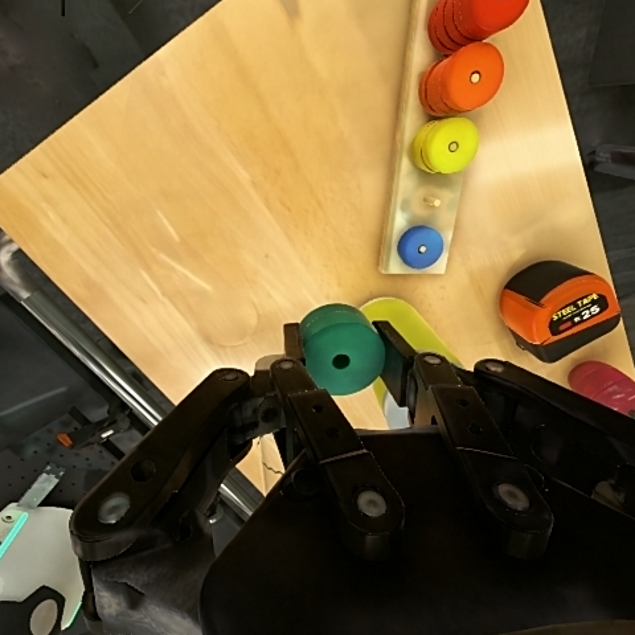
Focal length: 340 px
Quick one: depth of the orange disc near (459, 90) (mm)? roughly 212 mm
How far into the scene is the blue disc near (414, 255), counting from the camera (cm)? roughly 29.6 cm
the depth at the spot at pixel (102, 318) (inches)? roughly 12.0 in
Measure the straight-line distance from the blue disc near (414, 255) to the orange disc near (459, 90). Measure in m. roughly 0.125 m
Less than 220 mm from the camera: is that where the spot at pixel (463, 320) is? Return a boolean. false
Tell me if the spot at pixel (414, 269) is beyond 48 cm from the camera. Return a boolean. false
